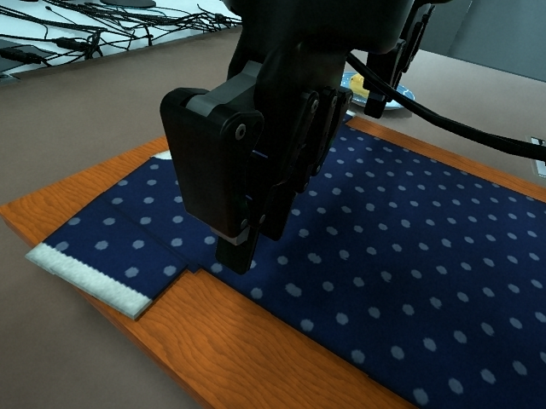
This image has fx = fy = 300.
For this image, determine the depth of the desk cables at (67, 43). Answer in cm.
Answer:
approx. 71.4cm
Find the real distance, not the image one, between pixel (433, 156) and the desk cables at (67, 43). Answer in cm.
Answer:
approx. 82.4cm
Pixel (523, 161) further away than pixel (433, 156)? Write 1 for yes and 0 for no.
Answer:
1
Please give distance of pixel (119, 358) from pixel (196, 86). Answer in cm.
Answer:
approx. 55.9cm
